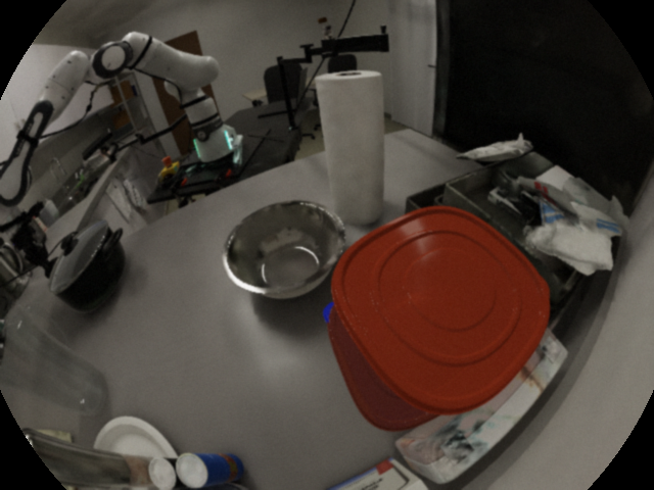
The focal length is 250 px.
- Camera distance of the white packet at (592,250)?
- Roughly 7.5 in
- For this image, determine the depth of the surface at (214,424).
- Roughly 9.9 in
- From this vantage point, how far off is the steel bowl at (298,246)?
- Roughly 18.2 in
